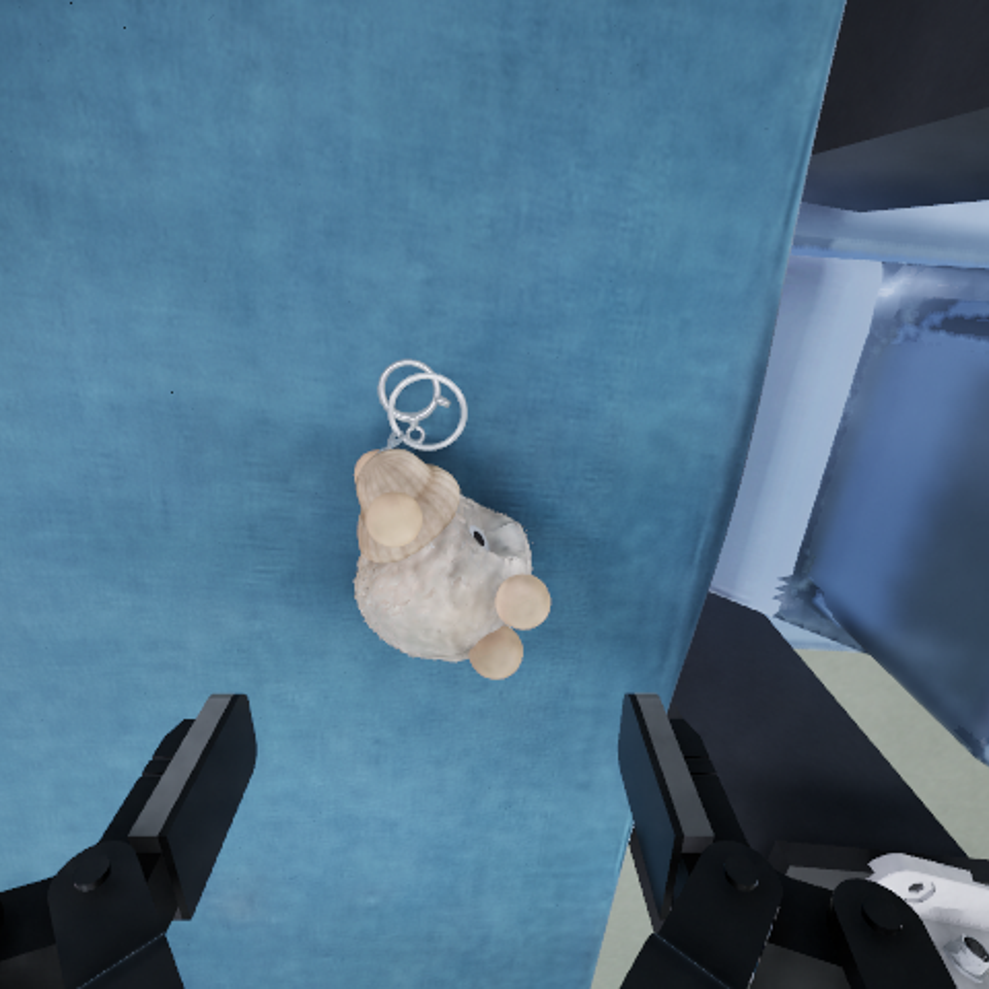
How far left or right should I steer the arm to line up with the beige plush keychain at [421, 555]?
8 mm to the left.
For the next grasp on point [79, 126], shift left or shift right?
Left.
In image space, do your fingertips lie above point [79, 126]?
No.
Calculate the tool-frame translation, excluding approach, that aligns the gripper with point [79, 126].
115 mm to the left / 135 mm up.
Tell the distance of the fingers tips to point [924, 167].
About 404 mm.
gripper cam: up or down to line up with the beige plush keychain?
Up.
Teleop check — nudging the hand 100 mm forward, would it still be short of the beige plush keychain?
No.
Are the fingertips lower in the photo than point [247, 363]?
Yes.
